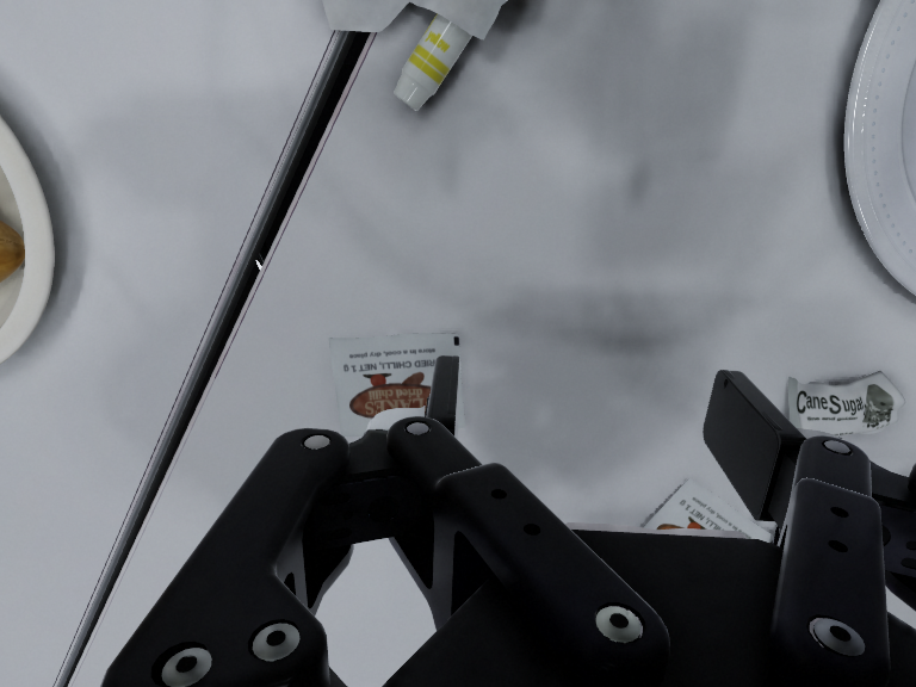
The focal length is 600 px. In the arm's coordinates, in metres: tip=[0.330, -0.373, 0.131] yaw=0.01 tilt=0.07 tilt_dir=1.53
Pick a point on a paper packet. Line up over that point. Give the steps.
Paper packet: at (880, 408)
Where the gripper would land: (542, 294)
Gap right in the image ≈ 0.160 m
Gap up in the image ≈ -0.044 m
Image right, in the arm's axes = (cos(yaw), sin(yaw)) = (cos(0.01), sin(0.01)) = (1.000, 0.010)
Image up, in the arm's axes = (-sin(yaw), cos(yaw)) = (-0.010, 1.000)
Move = gap right * image right + gap up * image up = 0.160 * (1.000, 0.010) + (-0.044) * (-0.010, 1.000) = (0.160, -0.042) m
New position = tip + move = (0.330, -0.373) + (0.160, -0.042) = (0.490, -0.415) m
Length of the move = sqrt(0.160^2 + (-0.042)^2) = 0.165 m
Lined up before the move (within 0.02 m)? 0.165 >= 0.02, so no
